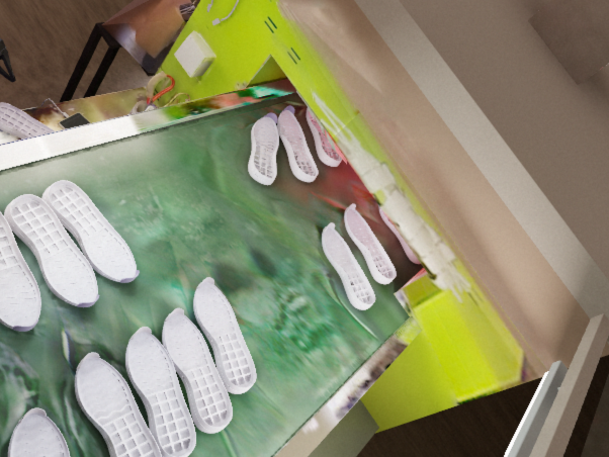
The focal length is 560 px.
Camera-to-white shoe sole at 5,119 range?
A: 139 cm B: 64 cm C: 95 cm
A: 139 cm
Camera distance of the spot at pixel 77,146?
A: 36 cm B: 21 cm C: 109 cm D: 63 cm
C: 109 cm
I'd like the distance from the camera to the spot at pixel 574,126.
A: 149 cm B: 86 cm
A: 149 cm
Range to the spot at pixel 197,286?
A: 109 cm B: 230 cm C: 159 cm D: 75 cm
A: 109 cm
Depth reading at the spot at pixel 590,272?
A: 115 cm B: 34 cm C: 63 cm D: 19 cm
A: 115 cm
Report the depth value at the spot at pixel 174,181.
A: 121 cm B: 85 cm
A: 121 cm
